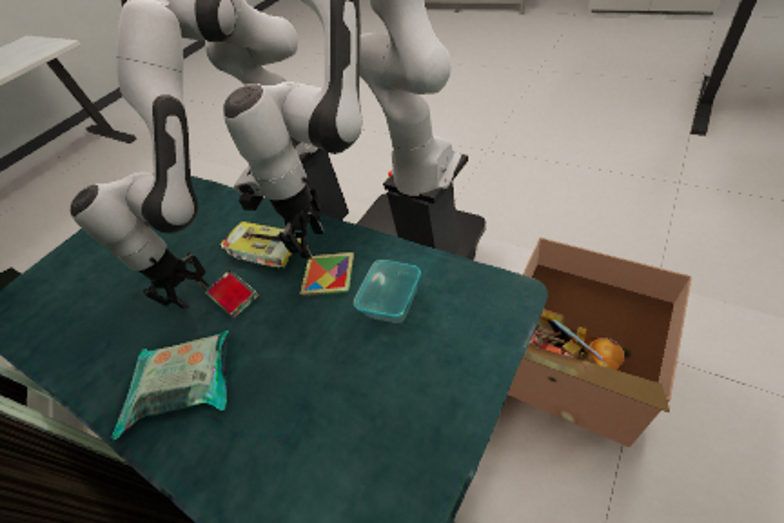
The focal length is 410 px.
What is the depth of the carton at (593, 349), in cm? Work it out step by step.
Physical size ≈ 57.1 cm
Opposite edges: (575, 424), (617, 258)
Size in the image = √((617 - 575)² + (424 - 258)²) = 171 px
Distance = focal length × physical size / size in the image = 410 × 57.1 / 171 = 136.9 cm
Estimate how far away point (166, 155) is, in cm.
76.9
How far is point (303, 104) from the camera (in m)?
0.66
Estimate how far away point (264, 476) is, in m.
0.73
